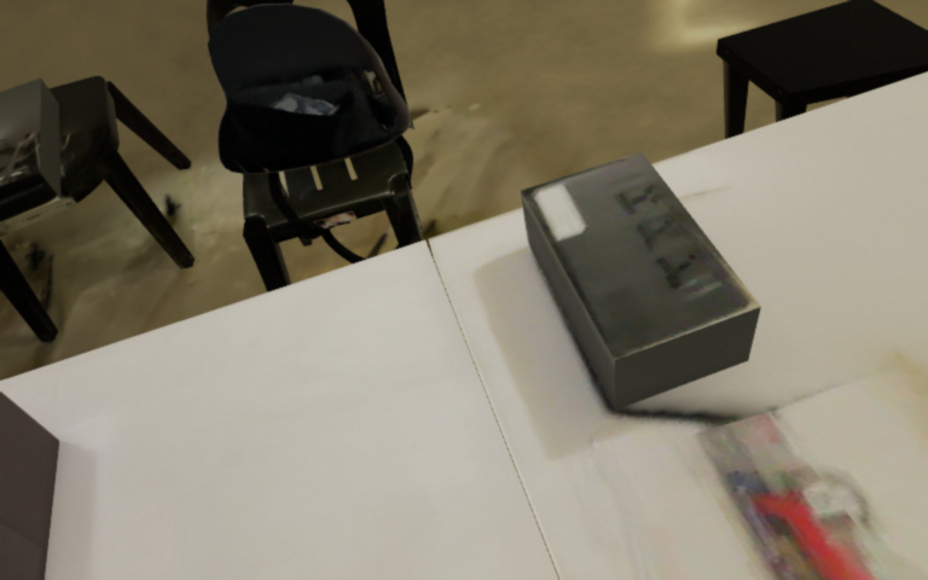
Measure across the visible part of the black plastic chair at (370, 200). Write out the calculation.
Real size ≈ 24.7 cm
Edge pixels: (297, 221), (410, 190)
Apparent size = sqrt((410 - 297)^2 + (221 - 190)^2) = 117 px
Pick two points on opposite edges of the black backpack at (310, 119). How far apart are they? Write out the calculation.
Real size ≈ 37.4 cm
Edge pixels: (262, 173), (373, 49)
Apparent size = sqrt((373 - 262)^2 + (173 - 49)^2) = 166 px
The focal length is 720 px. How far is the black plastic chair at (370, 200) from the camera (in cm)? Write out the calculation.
Depth = focal length * real size / apparent size = 720 * 24.7 / 117 = 152.0 cm
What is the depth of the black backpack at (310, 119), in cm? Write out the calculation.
Depth = focal length * real size / apparent size = 720 * 37.4 / 166 = 162.2 cm
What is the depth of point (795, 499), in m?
0.638
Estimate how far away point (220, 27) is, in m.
1.557
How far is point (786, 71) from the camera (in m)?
1.568
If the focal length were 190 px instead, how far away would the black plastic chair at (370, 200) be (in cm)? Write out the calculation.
Depth = focal length * real size / apparent size = 190 * 24.7 / 117 = 40.1 cm
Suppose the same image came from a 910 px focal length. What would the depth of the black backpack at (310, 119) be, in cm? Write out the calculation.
Depth = focal length * real size / apparent size = 910 * 37.4 / 166 = 205.0 cm
